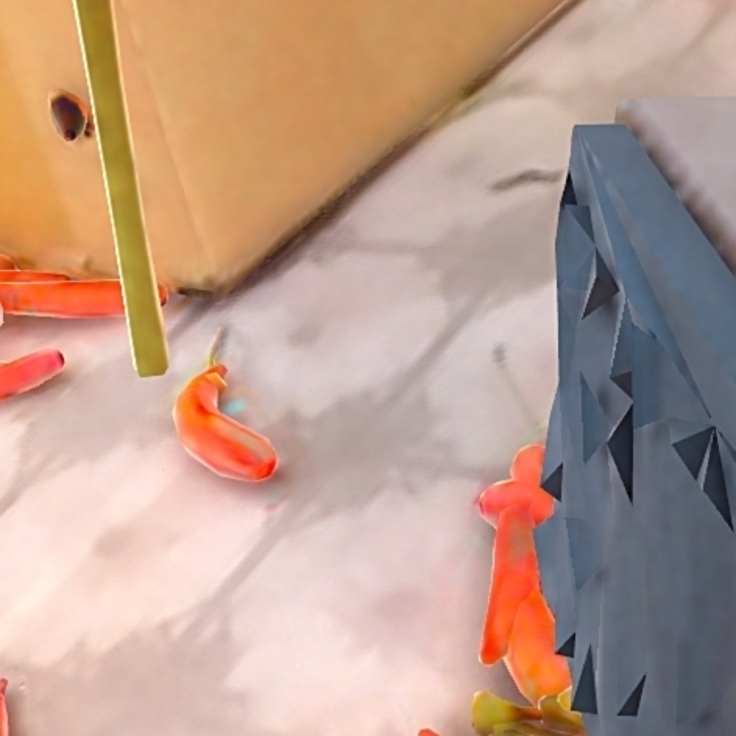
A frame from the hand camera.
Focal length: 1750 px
The distance from the camera to the surface at (122, 690) is 37 cm.
The segment joining the surface at (283, 150) and the surface at (462, 493) has a length of 15 cm.
From the viewpoint of this photo, the surface at (604, 152) is 7 cm away.
The surface at (122, 690) and the surface at (119, 336) sit about 15 cm from each other.
